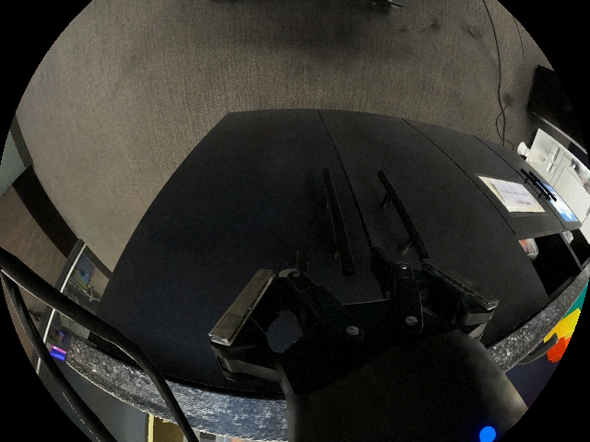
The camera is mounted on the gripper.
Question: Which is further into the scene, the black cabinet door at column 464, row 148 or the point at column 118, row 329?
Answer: The black cabinet door at column 464, row 148

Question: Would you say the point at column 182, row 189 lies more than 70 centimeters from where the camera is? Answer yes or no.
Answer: No

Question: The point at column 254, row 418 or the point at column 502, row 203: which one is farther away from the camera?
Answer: The point at column 502, row 203

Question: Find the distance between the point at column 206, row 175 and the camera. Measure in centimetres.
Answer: 32.5 centimeters

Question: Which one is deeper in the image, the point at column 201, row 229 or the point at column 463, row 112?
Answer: The point at column 463, row 112

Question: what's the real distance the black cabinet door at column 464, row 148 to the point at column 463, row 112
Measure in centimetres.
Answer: 42.1 centimeters

